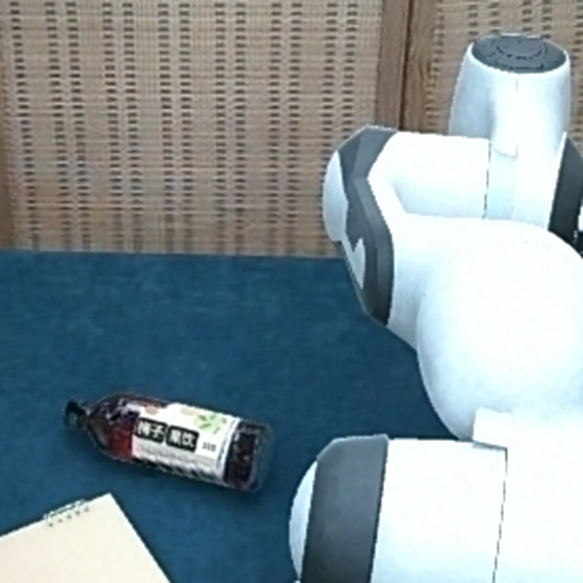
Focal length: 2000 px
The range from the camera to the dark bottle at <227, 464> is one hundred eighty-nine centimetres.
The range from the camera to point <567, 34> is two hundred thirty-one centimetres.
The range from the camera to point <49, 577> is one hundred eighty-four centimetres.
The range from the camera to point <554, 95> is one hundred forty-three centimetres.
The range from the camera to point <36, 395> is two hundred one centimetres.
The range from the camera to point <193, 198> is two hundred forty-six centimetres.
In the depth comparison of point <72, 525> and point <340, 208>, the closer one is point <340, 208>.
